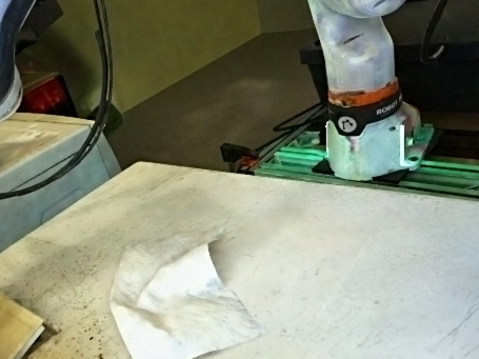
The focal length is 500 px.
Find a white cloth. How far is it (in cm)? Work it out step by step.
Location: (178, 286)
Opposite edges: (115, 321), (219, 280)
Span in the image = √((219 - 115)² + (321 - 280)²) = 112 px
Actual span ≈ 13.2 cm
Depth = focal length · actual span / span in the image = 500 · 13.2 / 112 = 58.9 cm
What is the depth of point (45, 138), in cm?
104.4
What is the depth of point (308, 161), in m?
1.06
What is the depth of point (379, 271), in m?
0.55
